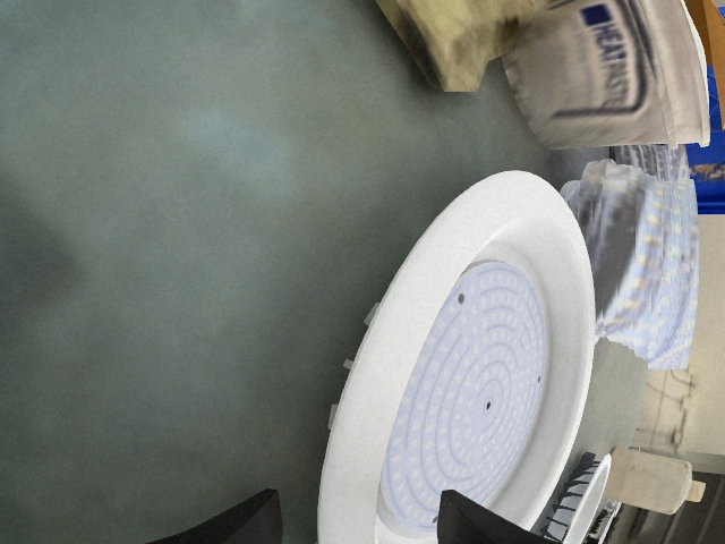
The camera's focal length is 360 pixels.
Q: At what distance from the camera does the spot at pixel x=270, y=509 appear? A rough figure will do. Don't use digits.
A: six centimetres
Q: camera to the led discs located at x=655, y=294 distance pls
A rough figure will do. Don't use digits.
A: thirteen centimetres
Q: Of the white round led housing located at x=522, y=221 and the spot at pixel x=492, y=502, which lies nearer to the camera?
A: the white round led housing located at x=522, y=221
